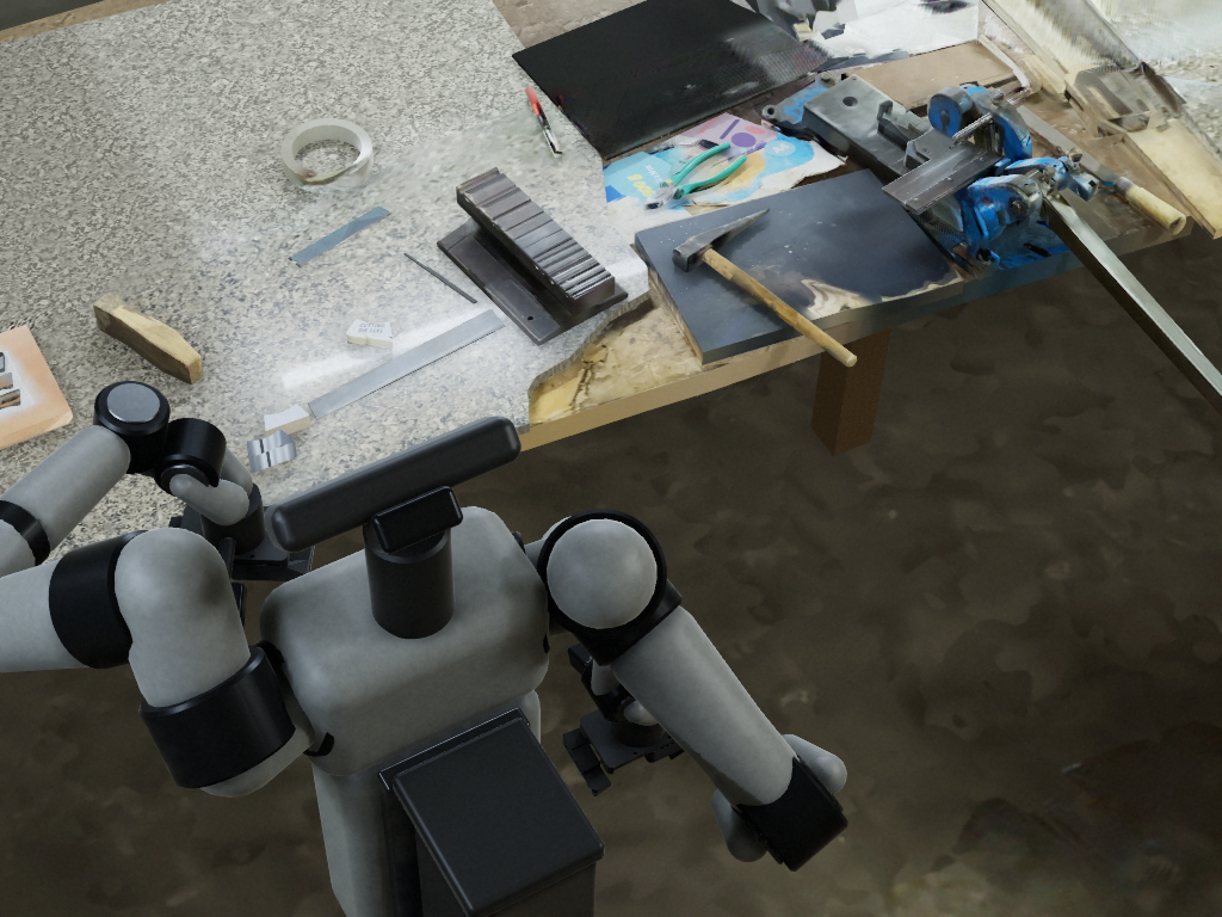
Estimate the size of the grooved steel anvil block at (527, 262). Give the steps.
Actual span ≈ 21.2 cm
Edge pixels: (456, 192), (585, 320)
Span in the image = √((585 - 456)² + (320 - 192)²) = 182 px
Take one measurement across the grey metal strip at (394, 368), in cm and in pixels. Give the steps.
Actual span ≈ 23.5 cm
Edge pixels: (311, 410), (498, 317)
Span in the image = √((498 - 311)² + (410 - 317)²) = 209 px
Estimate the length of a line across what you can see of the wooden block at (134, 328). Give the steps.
Actual span ≈ 14.2 cm
Edge pixels: (95, 302), (202, 373)
Span in the image = √((202 - 95)² + (373 - 302)²) = 128 px
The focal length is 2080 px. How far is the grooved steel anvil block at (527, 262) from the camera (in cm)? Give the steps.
Depth = focal length · actual span / span in the image = 2080 · 21.2 / 182 = 242.3 cm
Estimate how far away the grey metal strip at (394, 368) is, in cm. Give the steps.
Depth = focal length · actual span / span in the image = 2080 · 23.5 / 209 = 233.9 cm
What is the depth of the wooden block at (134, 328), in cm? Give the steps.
Depth = focal length · actual span / span in the image = 2080 · 14.2 / 128 = 230.8 cm
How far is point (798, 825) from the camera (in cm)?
168.2
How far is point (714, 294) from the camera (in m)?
2.307
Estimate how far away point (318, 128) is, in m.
2.449
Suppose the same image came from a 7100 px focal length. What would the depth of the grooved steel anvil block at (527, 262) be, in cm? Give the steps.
Depth = focal length · actual span / span in the image = 7100 · 21.2 / 182 = 827.0 cm
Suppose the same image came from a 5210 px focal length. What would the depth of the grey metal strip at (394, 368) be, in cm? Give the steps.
Depth = focal length · actual span / span in the image = 5210 · 23.5 / 209 = 585.8 cm
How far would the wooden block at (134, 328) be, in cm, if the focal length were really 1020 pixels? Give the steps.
Depth = focal length · actual span / span in the image = 1020 · 14.2 / 128 = 113.2 cm
